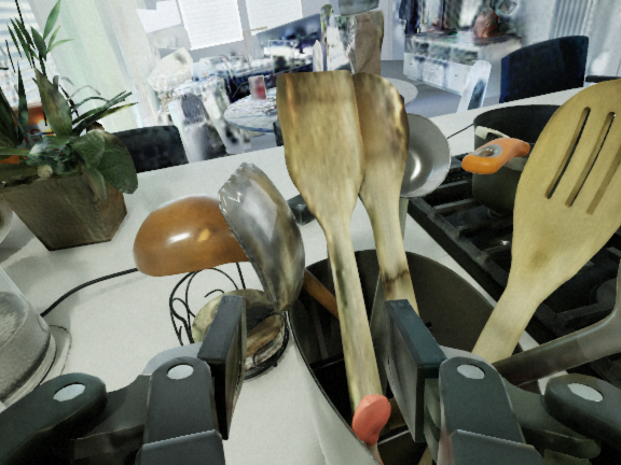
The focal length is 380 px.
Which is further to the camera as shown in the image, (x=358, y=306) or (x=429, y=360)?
(x=358, y=306)

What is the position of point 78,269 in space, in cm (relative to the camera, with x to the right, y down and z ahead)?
(-37.6, 6.0, 59.5)

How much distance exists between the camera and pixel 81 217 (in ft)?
2.04

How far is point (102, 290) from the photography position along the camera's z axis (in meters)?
0.54

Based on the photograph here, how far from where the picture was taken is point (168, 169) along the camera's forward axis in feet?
3.07

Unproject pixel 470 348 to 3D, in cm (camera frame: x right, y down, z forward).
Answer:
(10.8, 7.8, 25.9)

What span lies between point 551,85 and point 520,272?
1621 mm

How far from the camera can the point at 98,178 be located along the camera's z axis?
591 mm

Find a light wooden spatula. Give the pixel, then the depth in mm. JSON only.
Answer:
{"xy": [318, 152], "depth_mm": 267}

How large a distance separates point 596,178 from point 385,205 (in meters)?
0.13

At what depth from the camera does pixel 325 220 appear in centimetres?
26.7

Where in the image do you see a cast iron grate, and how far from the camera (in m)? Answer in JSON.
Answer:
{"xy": [487, 261], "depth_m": 0.475}

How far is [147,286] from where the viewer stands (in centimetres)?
53.8

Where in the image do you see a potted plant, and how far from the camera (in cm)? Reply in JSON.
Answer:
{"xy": [72, 209], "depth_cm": 61.0}

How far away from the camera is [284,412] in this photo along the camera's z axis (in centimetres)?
35.3

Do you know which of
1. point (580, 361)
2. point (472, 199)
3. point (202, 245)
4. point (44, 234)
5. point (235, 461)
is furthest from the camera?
point (44, 234)

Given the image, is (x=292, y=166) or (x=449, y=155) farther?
(x=449, y=155)

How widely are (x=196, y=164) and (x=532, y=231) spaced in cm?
85.9

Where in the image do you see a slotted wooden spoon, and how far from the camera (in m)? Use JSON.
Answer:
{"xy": [553, 230], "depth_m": 0.202}

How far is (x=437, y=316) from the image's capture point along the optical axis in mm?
289

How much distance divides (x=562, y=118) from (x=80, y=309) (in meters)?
0.57

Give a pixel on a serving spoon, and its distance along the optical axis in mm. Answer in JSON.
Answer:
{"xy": [274, 268], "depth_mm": 223}
